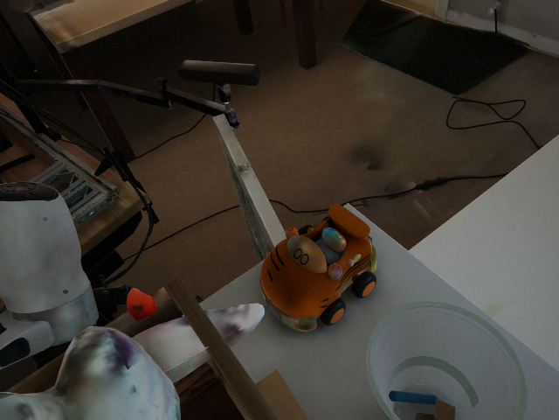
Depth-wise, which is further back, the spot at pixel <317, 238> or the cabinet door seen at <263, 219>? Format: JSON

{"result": "cabinet door seen at <263, 219>"}

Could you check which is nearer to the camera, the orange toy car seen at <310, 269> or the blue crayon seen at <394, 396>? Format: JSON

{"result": "blue crayon"}

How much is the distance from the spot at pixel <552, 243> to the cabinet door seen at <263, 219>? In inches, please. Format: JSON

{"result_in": 18.5}

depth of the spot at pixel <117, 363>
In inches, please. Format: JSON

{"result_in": 6.2}

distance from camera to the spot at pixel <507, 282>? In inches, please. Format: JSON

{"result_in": 24.9}

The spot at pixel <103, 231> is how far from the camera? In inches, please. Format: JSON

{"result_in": 40.3}

